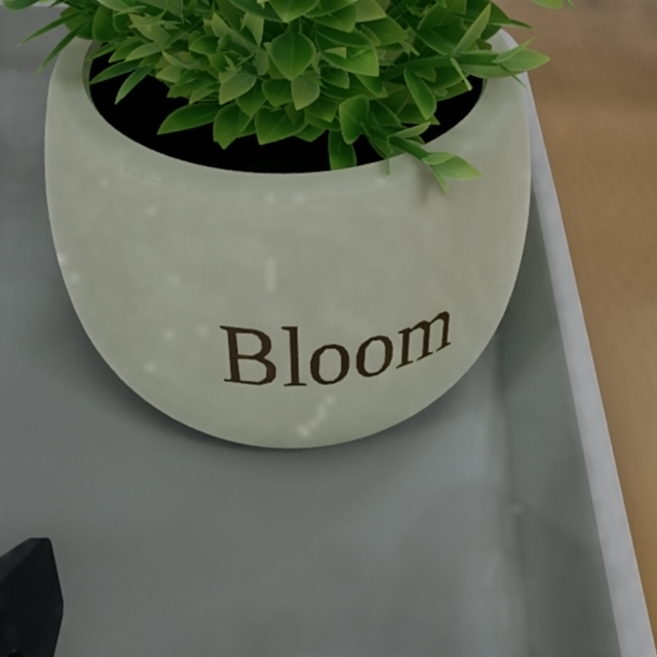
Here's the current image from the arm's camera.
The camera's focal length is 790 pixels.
The potted plant at (187,193) has a depth from the camera of 143 millimetres.
Point (246,26) has a depth from the camera of 147 millimetres.
Point (576,242) has a depth from the camera of 259 millimetres.
Point (514,187) has a depth from the camera of 168 millimetres.
Point (50,166) has a depth from the camera of 168 millimetres.
